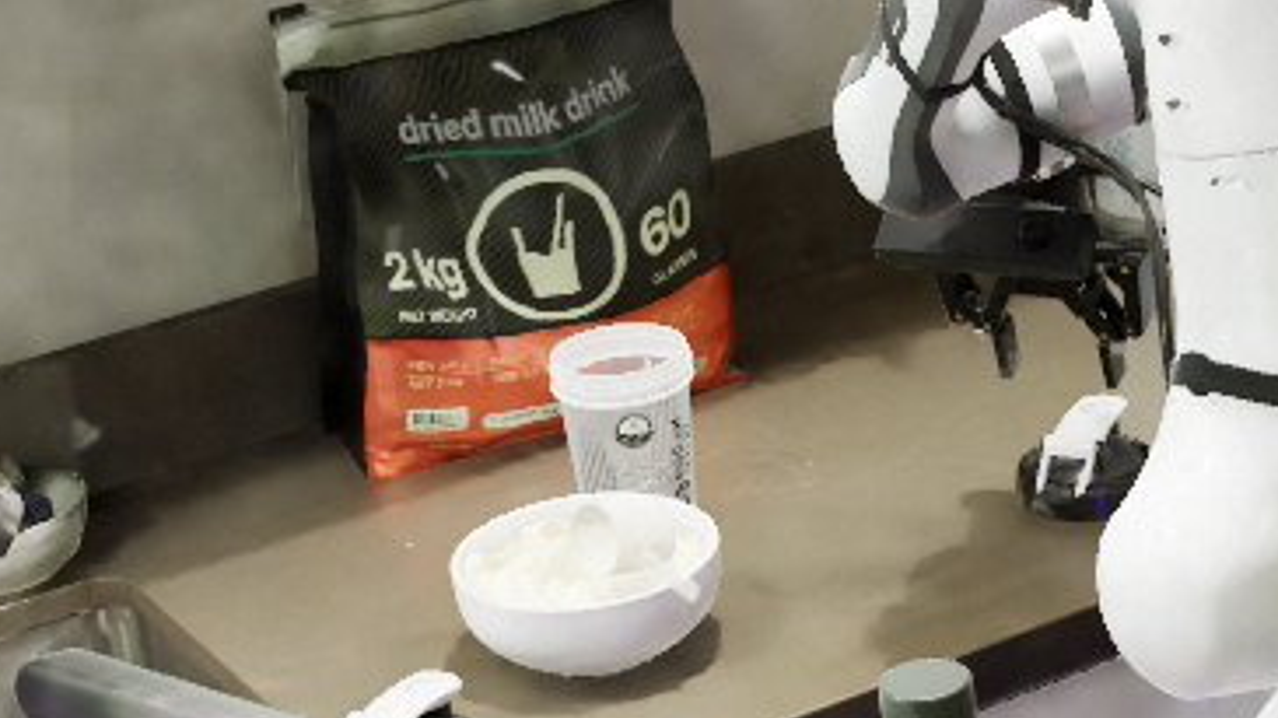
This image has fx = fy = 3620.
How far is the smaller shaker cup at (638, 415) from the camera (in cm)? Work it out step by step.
True span ~ 8.0 cm
Edge pixels: (564, 417), (689, 414)
Span in the image = sqrt((689 - 564)**2 + (417 - 414)**2) = 125 px
Distance from the camera = focal length * true span / span in the image = 3620 * 8.0 / 125 = 231.7 cm
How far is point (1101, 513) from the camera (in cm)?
234.4
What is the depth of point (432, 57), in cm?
245.4
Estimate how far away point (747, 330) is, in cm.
270.2
